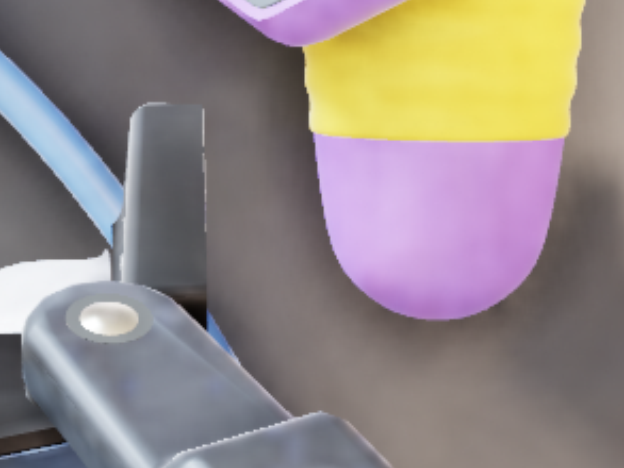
> Camera distance of point (94, 305) in centimeters? Return JSON.
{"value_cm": 12.1}
> What distance separates point (250, 252) from the camera in centimeters? Return JSON.
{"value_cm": 22.1}
> Does the camera see point (282, 452) at a greater distance than point (45, 20)? Return JSON.
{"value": false}
> How far does the camera sit from point (26, 188) in centimeters? Return JSON.
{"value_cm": 22.0}
